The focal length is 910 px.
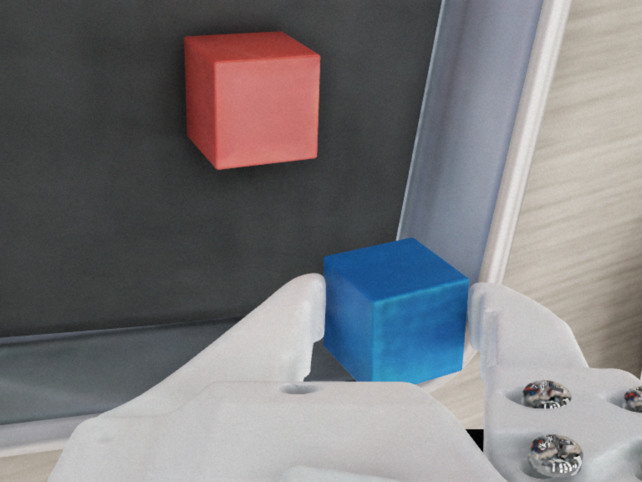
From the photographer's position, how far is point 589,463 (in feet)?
0.258

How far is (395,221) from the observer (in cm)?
20.5

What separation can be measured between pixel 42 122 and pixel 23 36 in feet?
0.051

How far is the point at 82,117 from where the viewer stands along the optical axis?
0.547 feet

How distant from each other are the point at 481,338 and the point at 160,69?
0.250ft

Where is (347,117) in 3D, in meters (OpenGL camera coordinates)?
(0.005, 0.026, -0.189)

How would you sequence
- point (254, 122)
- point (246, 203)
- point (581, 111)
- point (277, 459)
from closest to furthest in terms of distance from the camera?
point (277, 459), point (254, 122), point (246, 203), point (581, 111)

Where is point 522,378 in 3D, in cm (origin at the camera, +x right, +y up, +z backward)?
(2.2, -1.5, -9.7)

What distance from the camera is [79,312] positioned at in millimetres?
183

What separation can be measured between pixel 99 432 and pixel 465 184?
0.110 metres

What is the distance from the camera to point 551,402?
0.286 feet

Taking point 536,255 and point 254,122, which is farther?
point 536,255

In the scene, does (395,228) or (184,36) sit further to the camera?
(395,228)

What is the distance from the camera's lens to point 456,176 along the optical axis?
19.1 centimetres

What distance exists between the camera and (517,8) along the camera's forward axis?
0.172m

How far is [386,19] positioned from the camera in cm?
18.3

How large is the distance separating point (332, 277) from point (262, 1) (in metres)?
0.054
